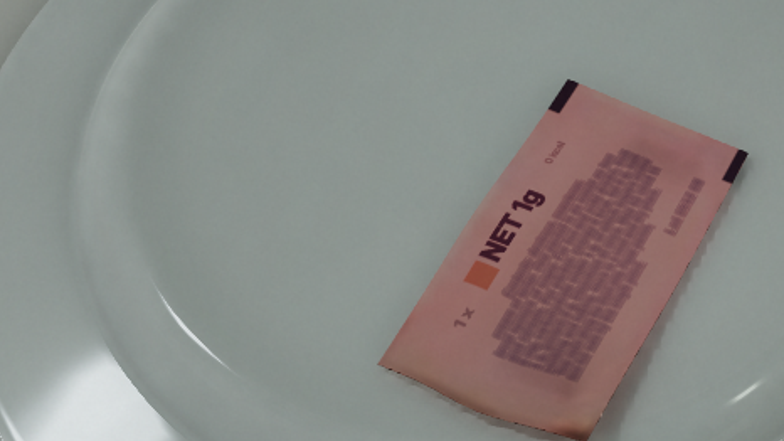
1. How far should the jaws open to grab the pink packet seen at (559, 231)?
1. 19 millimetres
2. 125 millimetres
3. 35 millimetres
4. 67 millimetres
3. 35 millimetres
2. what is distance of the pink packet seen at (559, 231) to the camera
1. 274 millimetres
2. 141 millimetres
1. 274 millimetres
